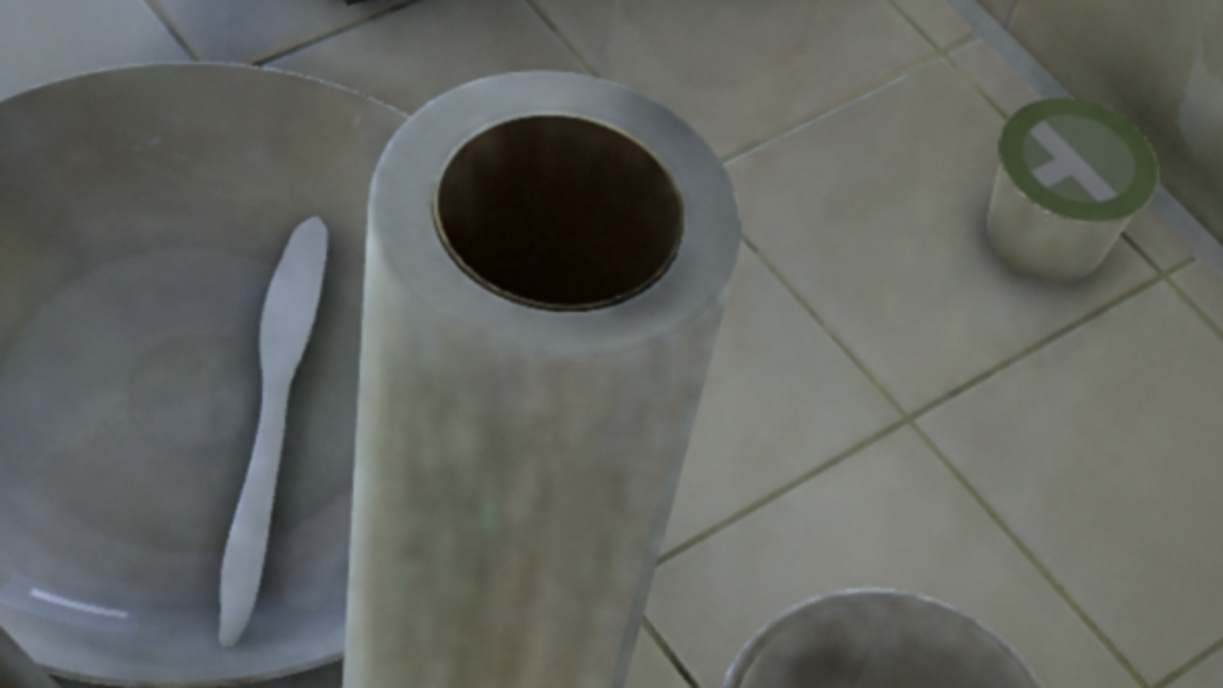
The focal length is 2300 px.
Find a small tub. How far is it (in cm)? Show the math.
Location: (1083, 195)
Edge pixels: (1000, 258), (1116, 113)
Apparent size = √((1116 - 1000)² + (258 - 113)²) = 186 px
Real size ≈ 5.9 cm
Distance from the camera = focal length · real size / apparent size = 2300 · 5.9 / 186 = 73.0 cm
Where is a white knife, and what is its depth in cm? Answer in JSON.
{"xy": [286, 348], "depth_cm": 66.8}
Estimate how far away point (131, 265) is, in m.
0.69
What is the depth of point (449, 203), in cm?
38.5
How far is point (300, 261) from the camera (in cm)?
69.1
